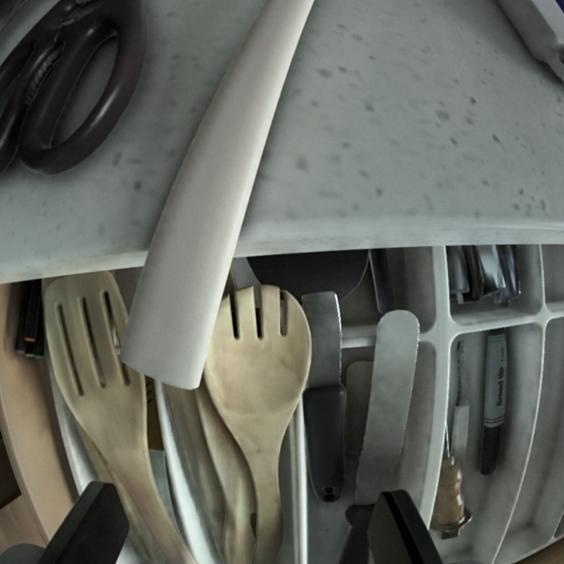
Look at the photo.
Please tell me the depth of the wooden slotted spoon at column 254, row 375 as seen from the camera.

Around 0.171m

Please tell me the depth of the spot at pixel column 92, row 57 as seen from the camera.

Around 0.085m

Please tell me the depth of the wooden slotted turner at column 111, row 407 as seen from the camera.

Around 0.161m

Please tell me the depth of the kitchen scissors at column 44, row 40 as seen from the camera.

Around 0.073m

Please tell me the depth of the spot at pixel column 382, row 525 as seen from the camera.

Around 0.060m

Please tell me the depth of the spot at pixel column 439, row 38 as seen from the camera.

Around 0.081m

